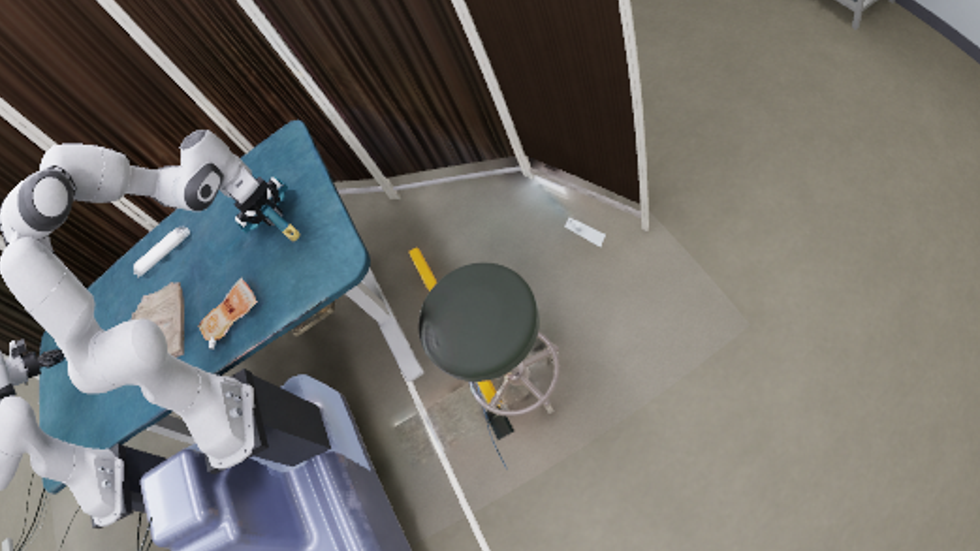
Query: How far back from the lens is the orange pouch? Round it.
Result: Approx. 1.3 meters.
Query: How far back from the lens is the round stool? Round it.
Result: Approx. 1.3 meters.
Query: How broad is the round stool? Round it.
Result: Approx. 0.3 meters.
